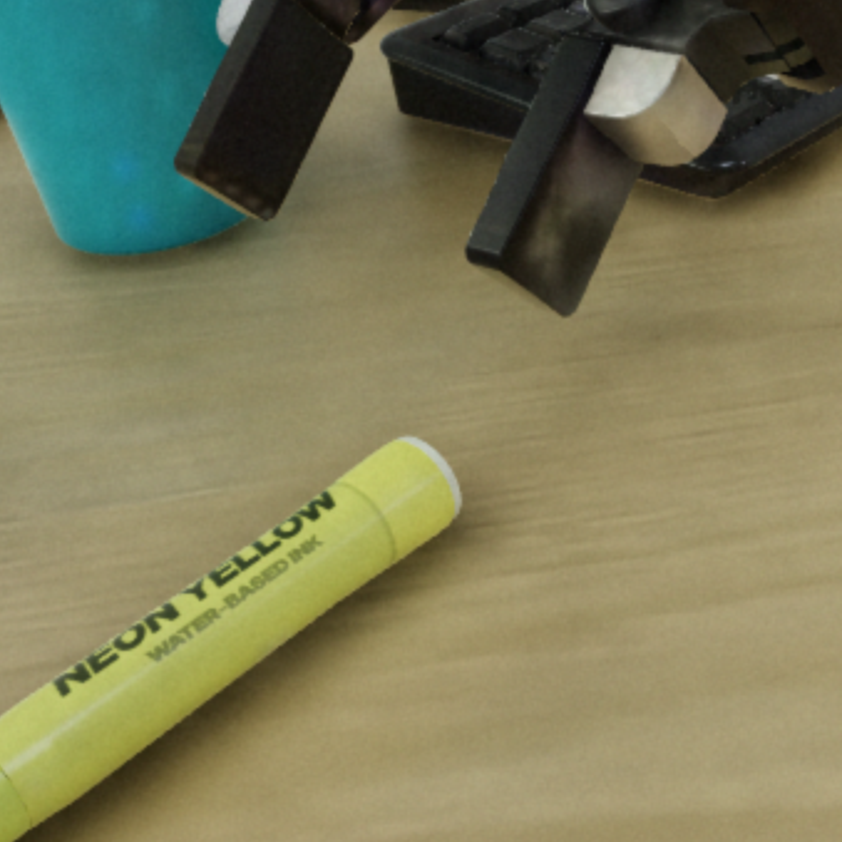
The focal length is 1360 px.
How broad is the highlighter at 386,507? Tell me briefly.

Side to side, the width of the highlighter at 386,507 is about 0.7 inches.

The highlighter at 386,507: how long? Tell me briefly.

Physically, the highlighter at 386,507 is about 3.5 inches in length.

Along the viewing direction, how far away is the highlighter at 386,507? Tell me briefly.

The z-distance from the camera to the highlighter at 386,507 is 9.4 inches.

